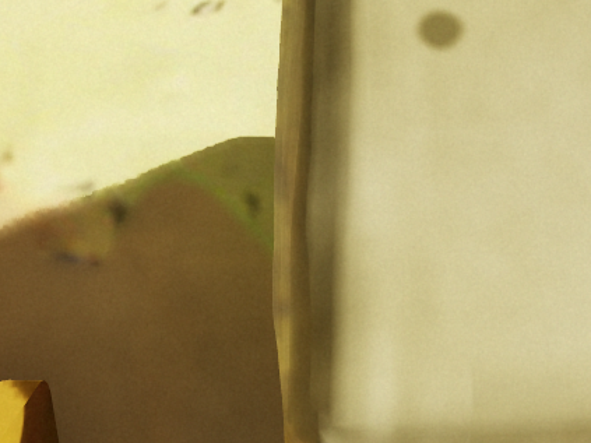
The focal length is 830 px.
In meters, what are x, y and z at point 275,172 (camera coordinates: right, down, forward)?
(-0.002, -0.006, 0.105)

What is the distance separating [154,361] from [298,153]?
0.072 m

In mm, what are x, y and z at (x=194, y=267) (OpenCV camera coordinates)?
(-16, 7, 133)

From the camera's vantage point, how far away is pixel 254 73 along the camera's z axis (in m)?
0.152

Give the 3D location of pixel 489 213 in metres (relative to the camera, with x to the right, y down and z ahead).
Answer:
(0.013, -0.001, 0.055)

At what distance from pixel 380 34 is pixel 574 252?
0.021 metres

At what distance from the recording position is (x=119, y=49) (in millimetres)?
153

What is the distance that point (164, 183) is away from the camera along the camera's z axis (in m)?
0.140

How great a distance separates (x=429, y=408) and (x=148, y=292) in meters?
0.087

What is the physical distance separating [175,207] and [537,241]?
0.301 ft

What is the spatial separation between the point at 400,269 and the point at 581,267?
0.012 m

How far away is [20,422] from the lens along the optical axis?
0.081 metres

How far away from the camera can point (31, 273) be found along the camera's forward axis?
0.431 ft

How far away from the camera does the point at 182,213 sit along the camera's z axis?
13.8cm

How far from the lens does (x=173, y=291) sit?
13.1cm

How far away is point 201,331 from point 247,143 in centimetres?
3.6

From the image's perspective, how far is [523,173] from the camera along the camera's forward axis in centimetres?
5.6

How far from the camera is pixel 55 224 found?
13.6cm
